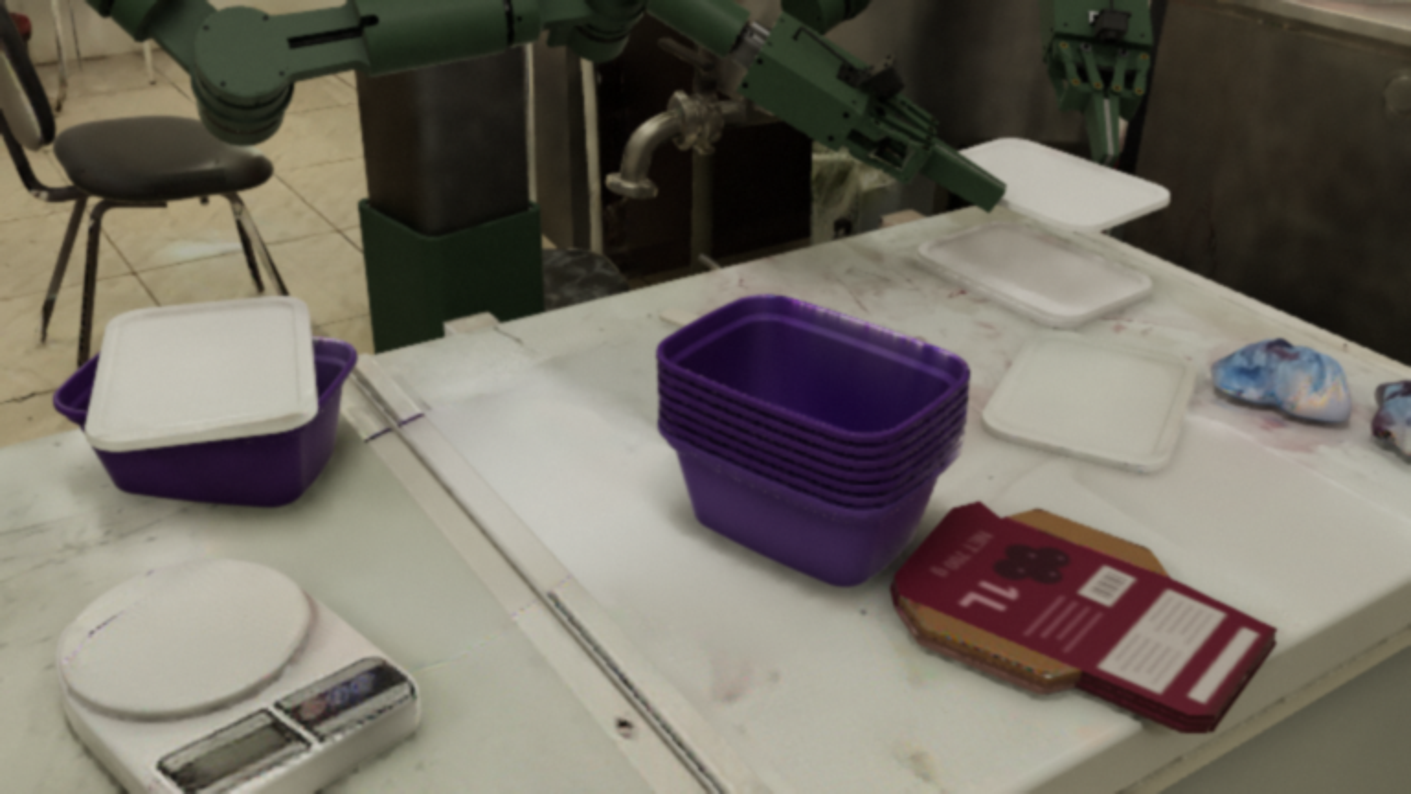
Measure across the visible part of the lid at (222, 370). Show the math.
Physical size: about 13.1 cm
Edge pixels: (94, 383), (313, 361)
Size in the image = sqrt((313 - 94)^2 + (383 - 361)^2) = 220 px
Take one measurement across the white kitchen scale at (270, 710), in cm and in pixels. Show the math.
Physical size: about 17.2 cm
Edge pixels: (57, 676), (413, 676)
Size in the image = 413 - 57 = 356 px
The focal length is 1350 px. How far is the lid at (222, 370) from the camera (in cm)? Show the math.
Depth = focal length * physical size / size in the image = 1350 * 13.1 / 220 = 80.4 cm
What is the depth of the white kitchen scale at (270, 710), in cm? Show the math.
Depth = focal length * physical size / size in the image = 1350 * 17.2 / 356 = 65.2 cm
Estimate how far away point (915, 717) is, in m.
0.699
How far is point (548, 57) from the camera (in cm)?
289.5
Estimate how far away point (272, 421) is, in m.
0.792
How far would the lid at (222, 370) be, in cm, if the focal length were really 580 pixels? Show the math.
Depth = focal length * physical size / size in the image = 580 * 13.1 / 220 = 34.5 cm
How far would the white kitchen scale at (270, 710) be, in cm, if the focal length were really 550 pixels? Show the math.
Depth = focal length * physical size / size in the image = 550 * 17.2 / 356 = 26.6 cm
